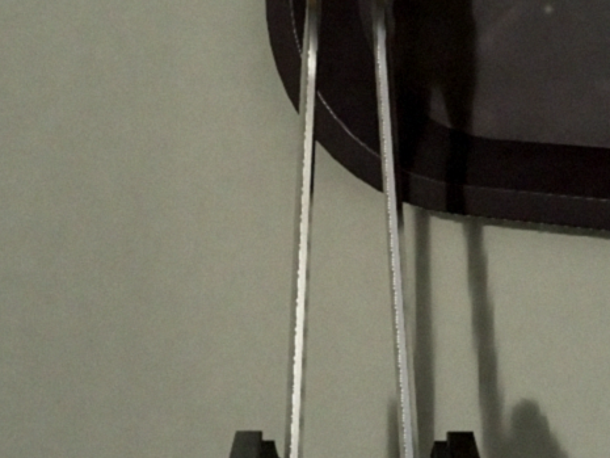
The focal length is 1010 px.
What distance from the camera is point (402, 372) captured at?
0.496ft

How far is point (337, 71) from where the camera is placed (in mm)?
238

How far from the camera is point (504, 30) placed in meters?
0.232

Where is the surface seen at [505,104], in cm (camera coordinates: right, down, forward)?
(4.7, -2.9, 23.5)

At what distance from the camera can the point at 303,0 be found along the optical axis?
9.20 inches

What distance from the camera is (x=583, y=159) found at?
22.6 cm

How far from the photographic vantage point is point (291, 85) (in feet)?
0.770

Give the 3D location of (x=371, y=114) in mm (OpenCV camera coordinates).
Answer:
(16, -27, 238)

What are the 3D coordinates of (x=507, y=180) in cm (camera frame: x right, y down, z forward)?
(4.5, -1.1, 22.2)

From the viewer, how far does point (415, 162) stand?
230 millimetres

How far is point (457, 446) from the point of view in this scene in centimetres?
15.1

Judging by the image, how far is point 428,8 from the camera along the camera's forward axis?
238 millimetres
